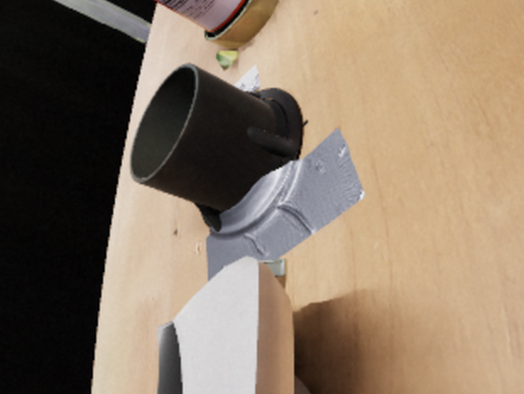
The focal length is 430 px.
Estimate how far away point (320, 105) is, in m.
0.244
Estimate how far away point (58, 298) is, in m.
0.594
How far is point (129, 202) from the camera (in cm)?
44.3
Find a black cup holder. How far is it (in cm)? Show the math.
Pixel: (215, 168)
Edge pixels: (181, 197), (248, 91)
Apparent size = √((248 − 181)² + (197 − 91)²) = 125 px
Physical size ≈ 7.5 cm
Distance = focal length × physical size ÷ apparent size = 430 × 7.5 ÷ 125 = 25.8 cm
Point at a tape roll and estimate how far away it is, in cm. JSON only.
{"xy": [240, 26], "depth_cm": 32.6}
